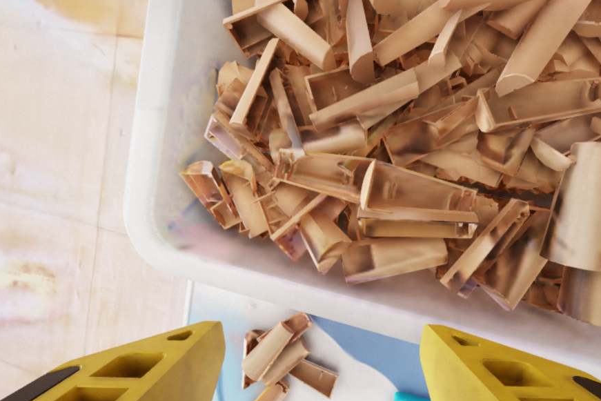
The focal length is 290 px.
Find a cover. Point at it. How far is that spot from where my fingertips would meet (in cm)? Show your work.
Where the fingertips would meet: at (321, 336), depth ≈ 9.2 cm
Cover: at (254, 362), depth ≈ 23.2 cm
Ahead = object depth − fingertip depth = 23.2 − 9.2 = 14.0 cm
Right of the fingertips ≈ -5.2 cm
Down from the fingertips ≈ 8.6 cm
Distance = √(ahead² + right² + down²) = √(14.0² + (-5.2)² + 8.6²) = 17.2 cm
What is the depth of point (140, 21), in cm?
86.7
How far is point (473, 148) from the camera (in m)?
0.142
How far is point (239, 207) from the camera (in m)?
0.169
